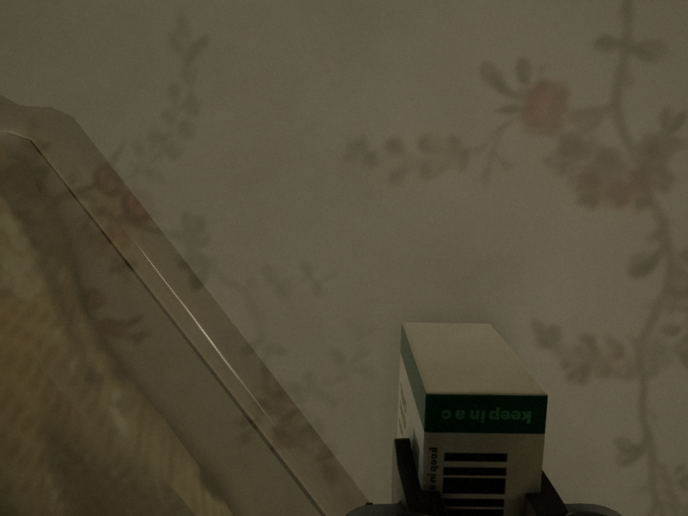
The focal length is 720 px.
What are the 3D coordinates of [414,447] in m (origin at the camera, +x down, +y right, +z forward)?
(0.039, 0.015, 0.151)

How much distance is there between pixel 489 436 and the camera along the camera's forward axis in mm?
137

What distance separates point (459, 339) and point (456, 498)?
42mm

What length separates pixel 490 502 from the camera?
13.9cm

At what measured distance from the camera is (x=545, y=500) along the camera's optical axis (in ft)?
0.45

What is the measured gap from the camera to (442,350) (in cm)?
16.2

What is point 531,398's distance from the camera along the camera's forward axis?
0.14 m

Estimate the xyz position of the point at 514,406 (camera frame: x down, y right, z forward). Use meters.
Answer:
(0.028, 0.032, 0.136)

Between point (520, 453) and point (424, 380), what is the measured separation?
2.2 cm

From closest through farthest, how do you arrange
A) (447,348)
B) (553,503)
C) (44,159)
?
(553,503) < (447,348) < (44,159)

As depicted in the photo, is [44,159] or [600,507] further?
[44,159]

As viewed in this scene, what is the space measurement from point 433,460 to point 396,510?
0.01 metres

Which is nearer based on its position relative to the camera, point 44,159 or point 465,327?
point 465,327

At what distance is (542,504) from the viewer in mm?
135

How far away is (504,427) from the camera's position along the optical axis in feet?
0.45

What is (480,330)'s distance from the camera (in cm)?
17.9
